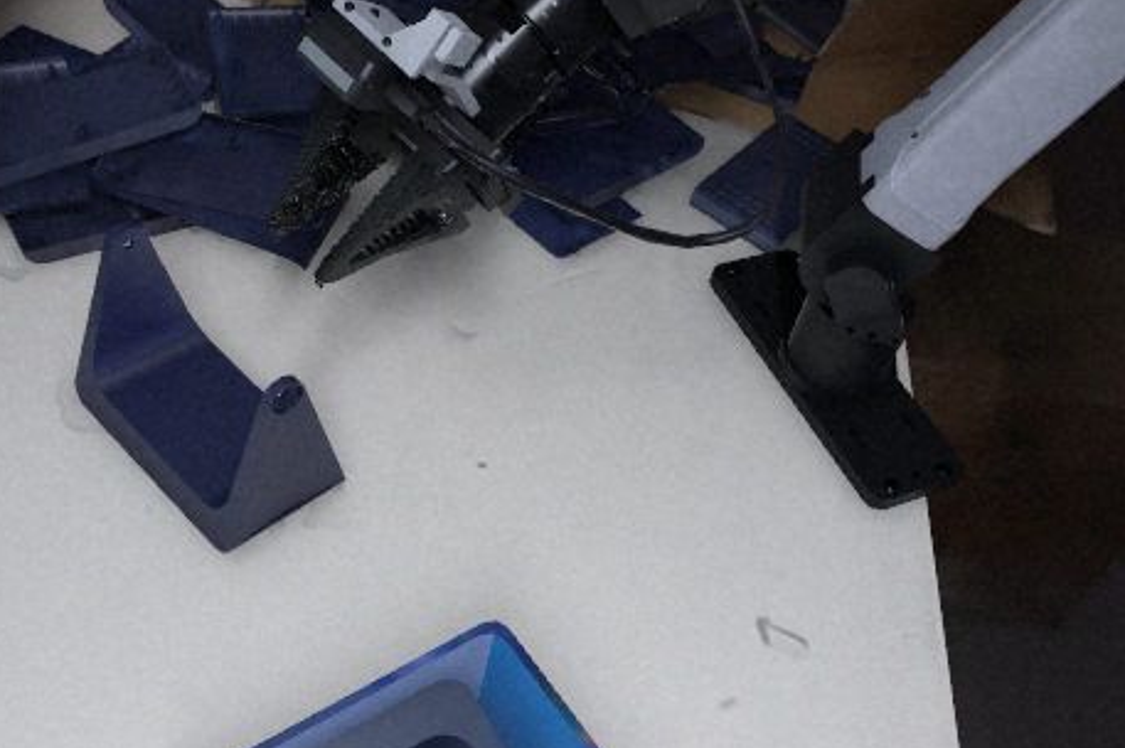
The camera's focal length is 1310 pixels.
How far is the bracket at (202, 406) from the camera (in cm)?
65.7
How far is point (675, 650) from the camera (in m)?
0.664
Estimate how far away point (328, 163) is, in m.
0.631
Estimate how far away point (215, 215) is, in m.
0.790
